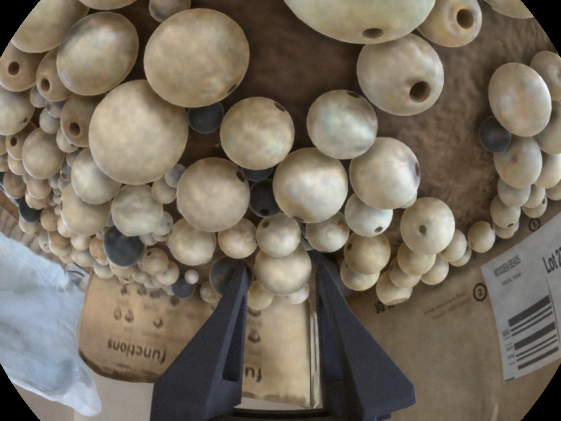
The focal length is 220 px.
the large bead at (307,195) / the medium bead at (347,121) distance	2.3 cm.
camera-to-medium bead at (347,121) distance	4.6 cm.
the pale bead at (223,199) depth	6.4 cm.
point (188,248) z-depth	9.2 cm.
range to the large bead at (307,195)	6.0 cm.
point (407,415) depth estimate	9.3 cm.
